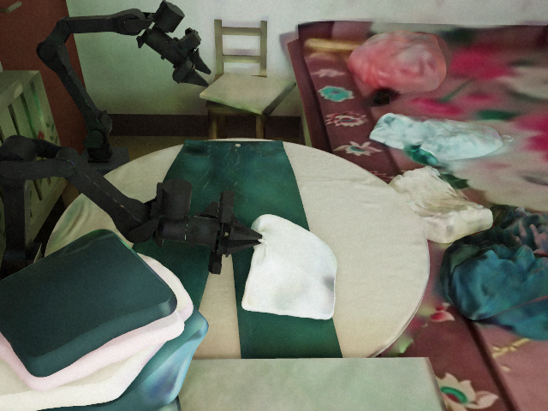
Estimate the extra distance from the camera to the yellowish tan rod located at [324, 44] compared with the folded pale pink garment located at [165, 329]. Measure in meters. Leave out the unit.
2.0
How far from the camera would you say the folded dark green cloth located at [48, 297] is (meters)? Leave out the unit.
0.6
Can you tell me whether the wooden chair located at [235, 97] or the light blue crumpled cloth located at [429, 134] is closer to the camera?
light blue crumpled cloth
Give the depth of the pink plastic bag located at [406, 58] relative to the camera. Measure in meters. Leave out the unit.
2.2
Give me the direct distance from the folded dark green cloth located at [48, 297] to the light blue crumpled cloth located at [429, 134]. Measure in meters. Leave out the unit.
1.5
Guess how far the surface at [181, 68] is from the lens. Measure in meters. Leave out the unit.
1.3
